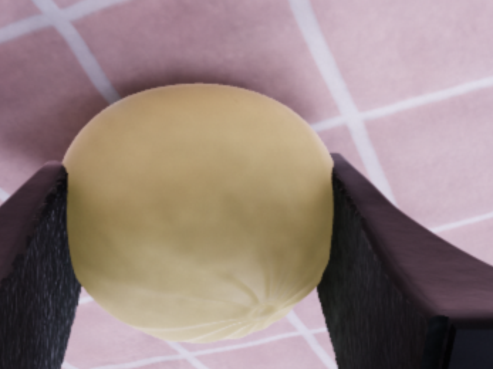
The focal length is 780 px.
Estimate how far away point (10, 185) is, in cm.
17.0
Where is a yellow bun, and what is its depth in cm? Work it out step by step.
Pixel: (189, 251)
Opposite edges: (66, 213), (333, 213)
Span in the image = 333 - 66 = 267 px
Physical span ≈ 4.6 cm
Depth = focal length * physical span / span in the image = 780 * 4.6 / 267 = 13.4 cm
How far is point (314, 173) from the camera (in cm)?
13.4
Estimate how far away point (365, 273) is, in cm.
11.6
